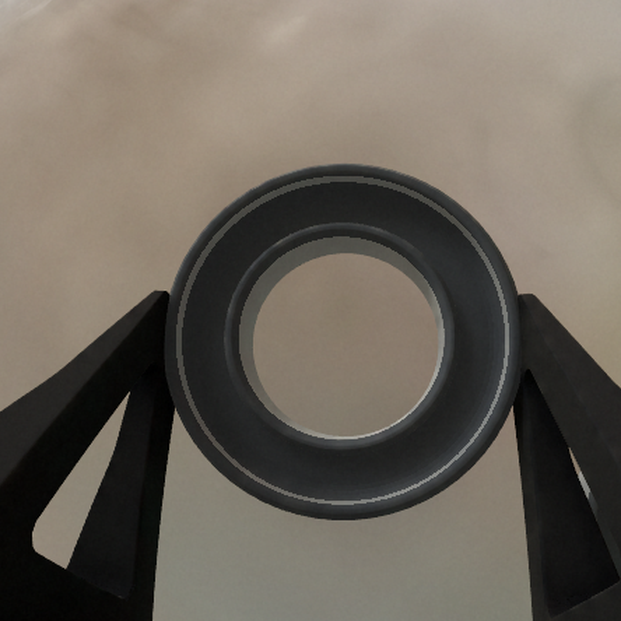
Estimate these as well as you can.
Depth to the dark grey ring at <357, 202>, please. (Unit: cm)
11.5 cm
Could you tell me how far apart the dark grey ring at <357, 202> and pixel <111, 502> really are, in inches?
3.2 in
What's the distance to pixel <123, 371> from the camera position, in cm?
9.1 cm
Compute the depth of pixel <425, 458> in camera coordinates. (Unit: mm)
103 mm
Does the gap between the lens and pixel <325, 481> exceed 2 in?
Yes
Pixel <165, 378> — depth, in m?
0.109 m
